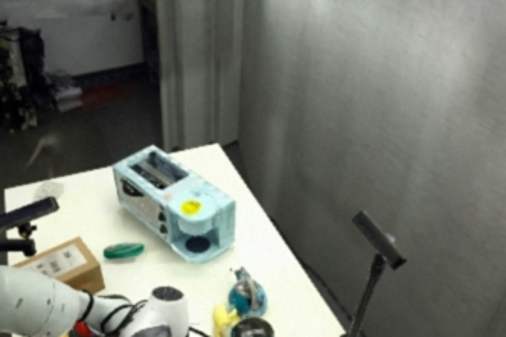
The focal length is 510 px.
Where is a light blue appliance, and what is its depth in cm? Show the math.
Pixel: (154, 203)
Opposite edges: (126, 157), (231, 248)
Size in pixels = √((231 − 126)² + (248 − 157)²) = 139 px
True size ≈ 49.5 cm
Distance = focal length × true size / size in pixels = 510 × 49.5 / 139 = 181.6 cm
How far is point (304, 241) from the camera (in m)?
2.580
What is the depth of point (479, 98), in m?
1.383
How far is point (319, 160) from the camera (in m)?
2.233
